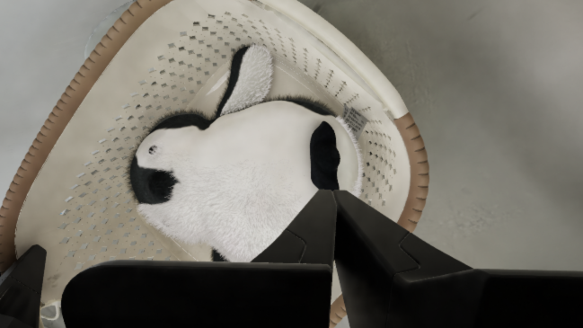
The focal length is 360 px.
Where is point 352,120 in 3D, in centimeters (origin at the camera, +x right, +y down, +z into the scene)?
(5.5, -3.9, 32.3)

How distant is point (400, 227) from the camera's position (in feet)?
0.258

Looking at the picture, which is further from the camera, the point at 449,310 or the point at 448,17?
the point at 448,17

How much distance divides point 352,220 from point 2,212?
28.1cm

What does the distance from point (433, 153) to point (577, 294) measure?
1.061 feet

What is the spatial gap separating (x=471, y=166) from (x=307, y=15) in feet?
0.722

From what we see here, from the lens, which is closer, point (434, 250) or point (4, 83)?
point (434, 250)

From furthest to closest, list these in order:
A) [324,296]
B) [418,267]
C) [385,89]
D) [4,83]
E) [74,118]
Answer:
[4,83], [74,118], [385,89], [418,267], [324,296]

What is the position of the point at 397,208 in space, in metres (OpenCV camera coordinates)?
(0.070, 0.029, 0.240)

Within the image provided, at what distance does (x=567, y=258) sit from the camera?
1.034ft

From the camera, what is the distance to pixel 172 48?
279 millimetres

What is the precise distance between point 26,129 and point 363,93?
0.328 metres

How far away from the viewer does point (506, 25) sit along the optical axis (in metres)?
0.289

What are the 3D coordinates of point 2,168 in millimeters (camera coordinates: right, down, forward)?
(-309, 5, 378)

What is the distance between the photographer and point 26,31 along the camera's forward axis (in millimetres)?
254

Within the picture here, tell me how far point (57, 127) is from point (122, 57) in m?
0.065

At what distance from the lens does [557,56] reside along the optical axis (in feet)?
0.919

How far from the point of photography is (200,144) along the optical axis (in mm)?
296

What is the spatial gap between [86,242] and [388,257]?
13.77 inches

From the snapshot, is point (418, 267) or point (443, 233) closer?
point (418, 267)

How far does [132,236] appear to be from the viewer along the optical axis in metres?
0.386

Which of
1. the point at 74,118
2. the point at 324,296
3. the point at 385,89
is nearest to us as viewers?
the point at 324,296

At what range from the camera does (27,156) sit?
0.802ft
